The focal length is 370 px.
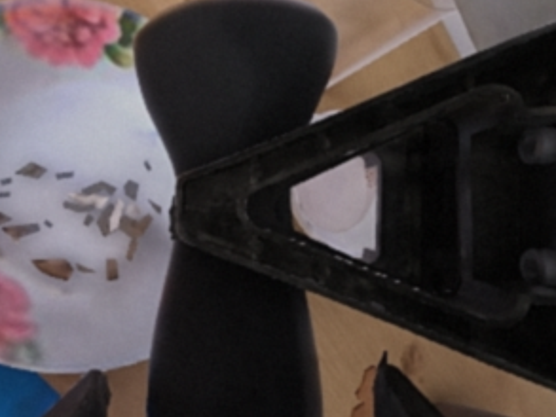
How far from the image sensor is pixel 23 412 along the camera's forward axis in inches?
25.11

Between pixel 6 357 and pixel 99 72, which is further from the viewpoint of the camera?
pixel 99 72

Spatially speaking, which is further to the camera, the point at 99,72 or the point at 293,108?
the point at 99,72

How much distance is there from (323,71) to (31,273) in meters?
0.193

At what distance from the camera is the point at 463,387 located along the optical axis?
0.404 meters

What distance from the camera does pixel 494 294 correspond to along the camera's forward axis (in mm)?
70

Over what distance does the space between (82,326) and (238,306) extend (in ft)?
0.521

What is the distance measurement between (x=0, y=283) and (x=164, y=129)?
16.1cm

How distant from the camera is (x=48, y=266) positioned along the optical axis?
0.657ft

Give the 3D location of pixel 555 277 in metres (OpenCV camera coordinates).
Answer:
(0.045, 0.011, 0.065)

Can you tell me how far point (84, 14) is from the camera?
201 mm

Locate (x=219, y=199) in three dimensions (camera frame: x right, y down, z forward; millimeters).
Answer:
(-13, -2, 77)

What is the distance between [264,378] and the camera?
0.078m

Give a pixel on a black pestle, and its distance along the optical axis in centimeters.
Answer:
(211, 330), 7.8 centimeters

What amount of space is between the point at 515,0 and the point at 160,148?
0.660 feet

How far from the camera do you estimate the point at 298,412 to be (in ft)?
0.270

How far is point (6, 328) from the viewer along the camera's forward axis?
173mm

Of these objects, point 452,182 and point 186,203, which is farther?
point 452,182
